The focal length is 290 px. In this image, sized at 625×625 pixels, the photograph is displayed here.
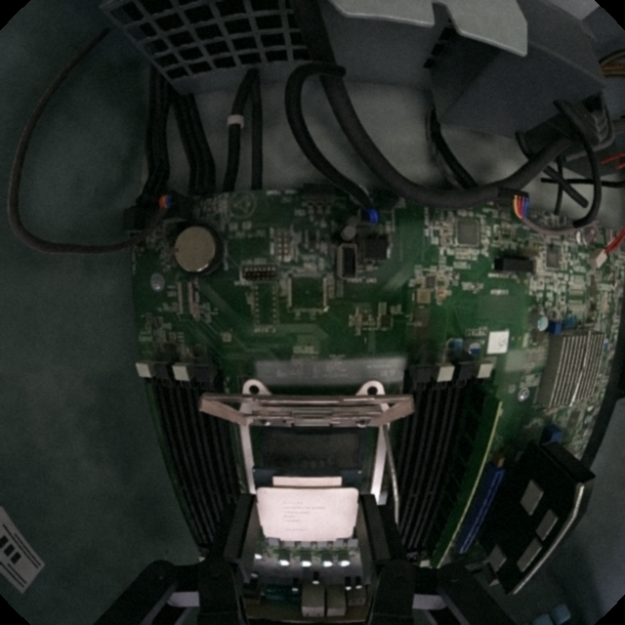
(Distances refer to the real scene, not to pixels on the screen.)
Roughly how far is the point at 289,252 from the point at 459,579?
14.3cm

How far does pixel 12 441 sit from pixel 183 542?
6.23 inches

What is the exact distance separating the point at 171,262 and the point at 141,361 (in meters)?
0.049

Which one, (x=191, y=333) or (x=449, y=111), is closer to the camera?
(x=449, y=111)

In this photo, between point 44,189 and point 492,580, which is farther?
point 492,580

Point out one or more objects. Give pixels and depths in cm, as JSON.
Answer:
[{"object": "memory module", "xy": [445, 520], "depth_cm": 12.4}]

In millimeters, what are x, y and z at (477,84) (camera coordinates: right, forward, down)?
(58, 68, -80)

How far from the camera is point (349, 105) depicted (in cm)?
8.8

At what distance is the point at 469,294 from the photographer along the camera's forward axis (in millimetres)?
124

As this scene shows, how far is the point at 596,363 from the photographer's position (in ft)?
0.378

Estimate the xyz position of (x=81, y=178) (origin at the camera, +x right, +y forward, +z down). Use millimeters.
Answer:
(-96, 84, -56)

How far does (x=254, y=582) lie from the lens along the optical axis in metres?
0.162

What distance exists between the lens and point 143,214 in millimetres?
118

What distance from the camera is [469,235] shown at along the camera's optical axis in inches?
4.69

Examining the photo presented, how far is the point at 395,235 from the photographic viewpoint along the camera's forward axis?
0.120 metres

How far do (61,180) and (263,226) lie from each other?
0.294 feet

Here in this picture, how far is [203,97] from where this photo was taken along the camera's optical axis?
121 mm

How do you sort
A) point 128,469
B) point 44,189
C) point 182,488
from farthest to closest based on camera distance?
point 182,488 → point 128,469 → point 44,189
